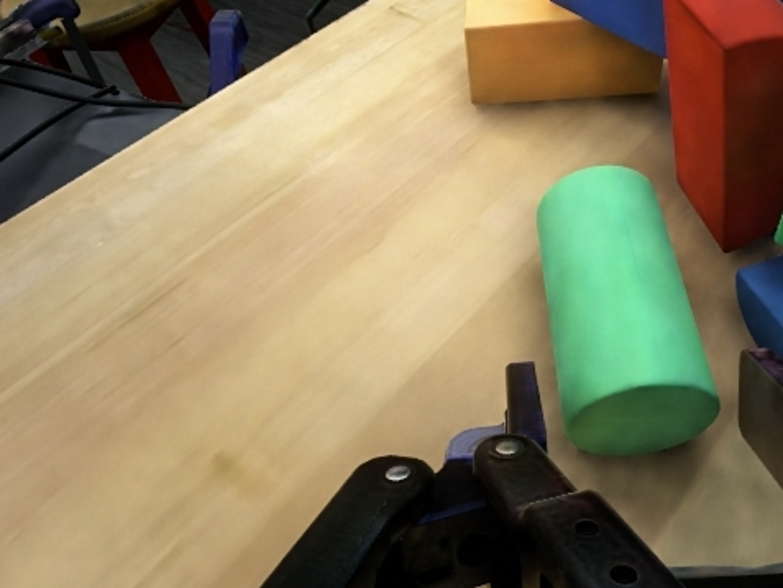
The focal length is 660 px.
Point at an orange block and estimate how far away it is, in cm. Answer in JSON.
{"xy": [527, 64], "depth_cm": 26.0}
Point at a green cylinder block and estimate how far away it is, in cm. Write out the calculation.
Location: (611, 240)
Edge pixels: (569, 174), (652, 451)
Span in the image = sqrt((652 - 569)^2 + (451 - 174)^2) = 289 px
Actual span: about 7.9 cm
Distance from the camera = focal length * actual span / span in the image = 660 * 7.9 / 289 = 18.0 cm
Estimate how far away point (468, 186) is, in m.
0.245
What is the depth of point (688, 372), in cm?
14.9
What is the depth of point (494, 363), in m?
0.195
